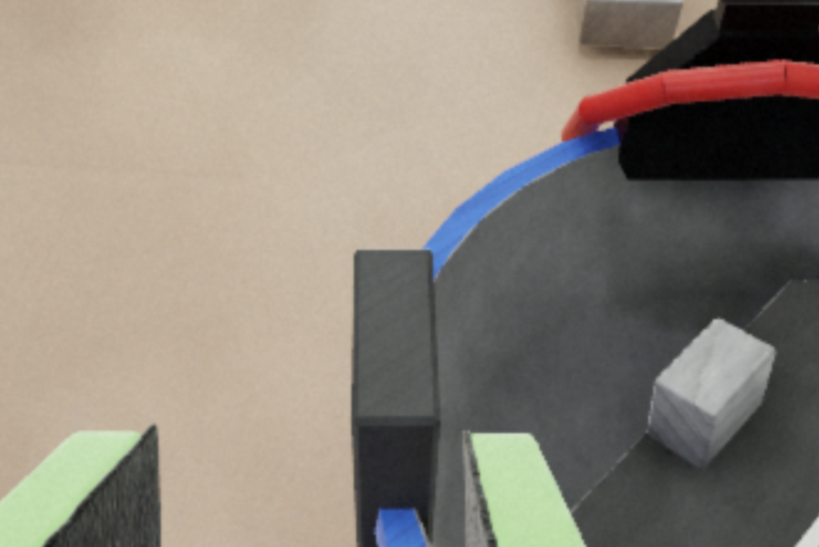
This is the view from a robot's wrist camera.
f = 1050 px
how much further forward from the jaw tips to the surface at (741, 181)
About 13.7 cm.

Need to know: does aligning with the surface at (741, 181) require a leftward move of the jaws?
No.

